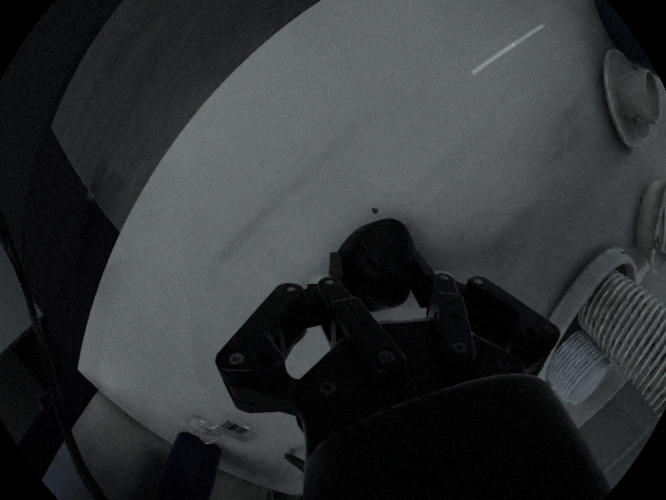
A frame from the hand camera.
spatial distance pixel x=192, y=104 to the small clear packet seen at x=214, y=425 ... 113 centimeters
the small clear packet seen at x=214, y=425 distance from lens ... 28 centimeters
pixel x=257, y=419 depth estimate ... 28 centimeters
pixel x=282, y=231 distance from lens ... 19 centimeters
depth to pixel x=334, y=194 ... 18 centimeters
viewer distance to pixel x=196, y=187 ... 17 centimeters
